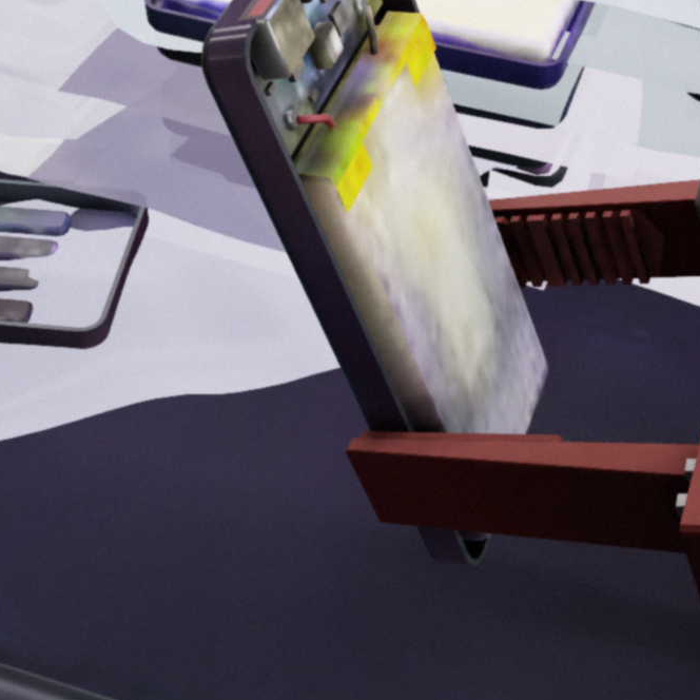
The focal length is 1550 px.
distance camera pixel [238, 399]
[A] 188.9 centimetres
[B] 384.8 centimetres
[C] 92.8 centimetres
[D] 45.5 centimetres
D

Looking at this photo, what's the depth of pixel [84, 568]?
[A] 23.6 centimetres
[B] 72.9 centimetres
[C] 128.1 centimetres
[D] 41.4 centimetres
D

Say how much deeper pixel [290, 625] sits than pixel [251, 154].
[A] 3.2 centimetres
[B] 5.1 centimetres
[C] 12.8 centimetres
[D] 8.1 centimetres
C

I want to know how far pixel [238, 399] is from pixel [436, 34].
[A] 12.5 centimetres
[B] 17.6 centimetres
A

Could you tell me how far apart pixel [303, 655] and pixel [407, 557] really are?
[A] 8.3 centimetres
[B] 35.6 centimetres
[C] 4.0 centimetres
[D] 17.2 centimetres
C

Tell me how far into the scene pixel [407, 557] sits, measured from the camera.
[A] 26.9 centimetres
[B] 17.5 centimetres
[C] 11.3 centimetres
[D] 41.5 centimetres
D

